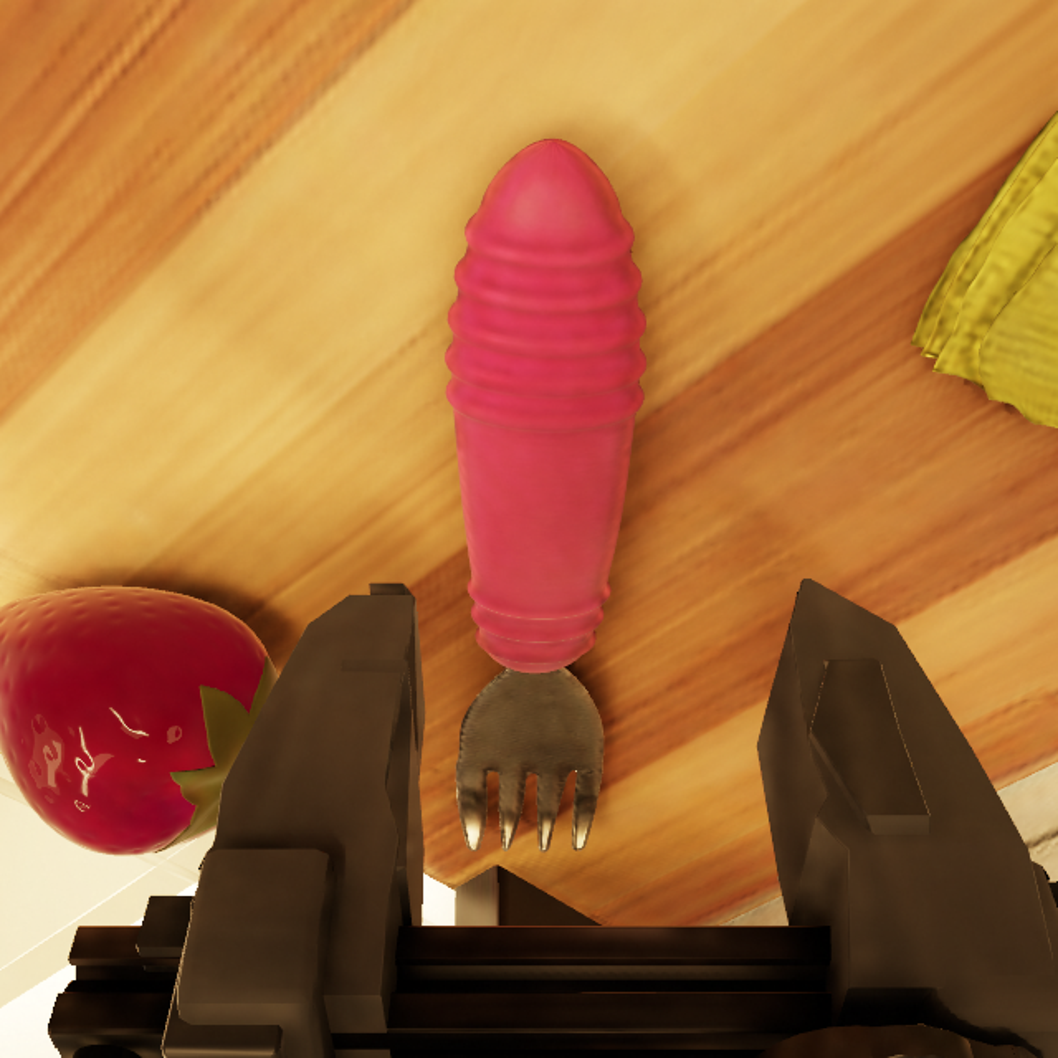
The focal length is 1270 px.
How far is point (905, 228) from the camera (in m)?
0.153
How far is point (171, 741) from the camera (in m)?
0.163
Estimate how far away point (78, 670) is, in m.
0.164
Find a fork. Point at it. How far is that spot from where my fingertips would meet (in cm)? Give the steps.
Where the fingertips would meet: pixel (590, 655), depth ≈ 14.6 cm
Fork: pixel (548, 344), depth ≈ 14.6 cm
Forward = object depth − fingertip depth = 14.6 − 14.6 = 0.0 cm
Right of the fingertips ≈ -0.5 cm
Down from the fingertips ≈ -3.6 cm
Distance = √(forward² + right² + down²) = √(0.0² + (-0.5)² + (-3.6)²) = 3.6 cm
